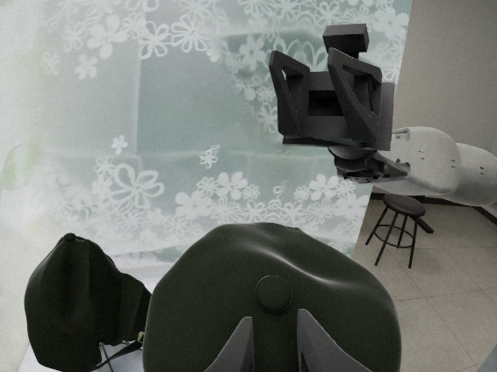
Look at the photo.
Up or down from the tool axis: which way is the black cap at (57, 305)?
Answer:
down
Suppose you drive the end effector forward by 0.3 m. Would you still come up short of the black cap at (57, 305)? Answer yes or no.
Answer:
no
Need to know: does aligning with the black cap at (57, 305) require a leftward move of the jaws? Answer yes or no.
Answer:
yes
